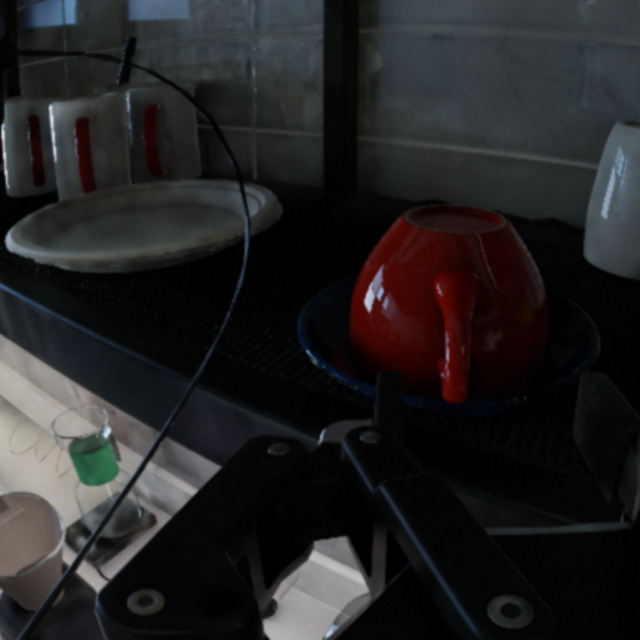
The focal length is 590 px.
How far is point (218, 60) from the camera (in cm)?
62.0
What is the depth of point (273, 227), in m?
0.472
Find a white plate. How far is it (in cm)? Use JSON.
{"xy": [191, 221], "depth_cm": 46.7}
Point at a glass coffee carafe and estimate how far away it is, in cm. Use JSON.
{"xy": [83, 443], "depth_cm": 83.3}
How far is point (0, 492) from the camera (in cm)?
100.6
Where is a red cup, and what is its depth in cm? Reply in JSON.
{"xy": [428, 283], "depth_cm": 22.6}
